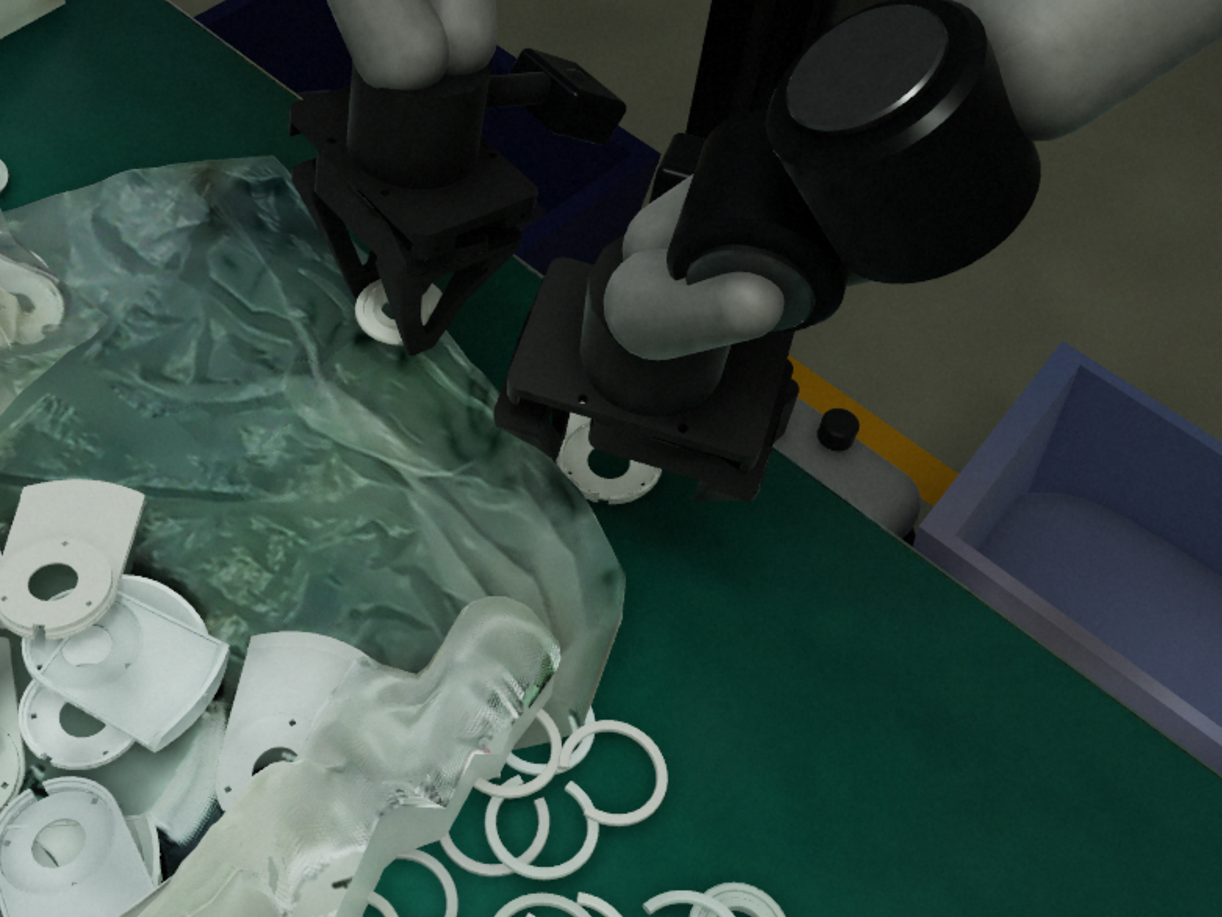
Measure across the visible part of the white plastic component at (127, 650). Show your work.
True size ≈ 5.6 cm
Edges: (90, 715), (153, 607)
Apparent size = √((153 - 90)² + (715 - 607)²) = 125 px
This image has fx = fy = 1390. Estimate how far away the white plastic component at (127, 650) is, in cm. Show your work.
Distance = focal length · true size / apparent size = 1390 · 5.6 / 125 = 62.3 cm
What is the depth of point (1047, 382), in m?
1.46
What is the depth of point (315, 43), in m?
1.89
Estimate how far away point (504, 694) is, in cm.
58.8
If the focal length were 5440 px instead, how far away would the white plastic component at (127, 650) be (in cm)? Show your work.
Distance = focal length · true size / apparent size = 5440 · 5.6 / 125 = 243.7 cm
